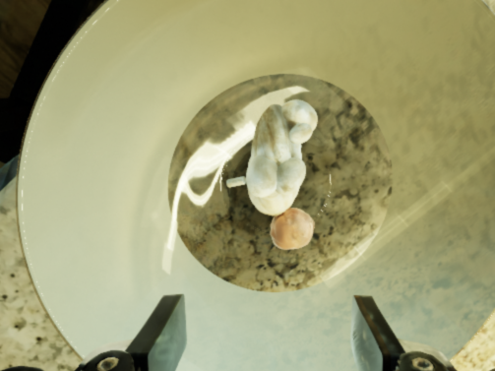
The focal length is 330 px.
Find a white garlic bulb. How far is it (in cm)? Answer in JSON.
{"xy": [281, 180], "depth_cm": 22.6}
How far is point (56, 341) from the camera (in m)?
0.300
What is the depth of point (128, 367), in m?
0.080
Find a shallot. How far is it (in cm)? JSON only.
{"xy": [296, 230], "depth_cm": 24.9}
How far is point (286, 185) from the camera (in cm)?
22.6
